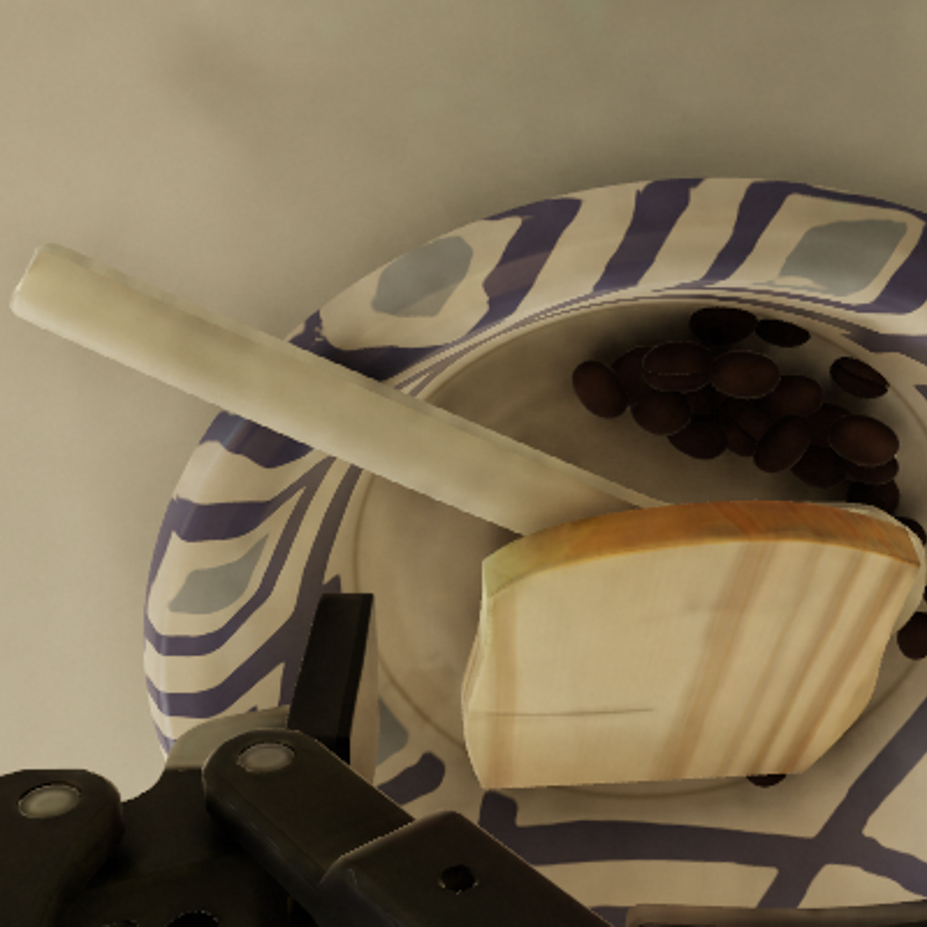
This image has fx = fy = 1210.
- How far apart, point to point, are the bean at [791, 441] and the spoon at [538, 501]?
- Approximately 5 cm.
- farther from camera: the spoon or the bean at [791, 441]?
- The bean.
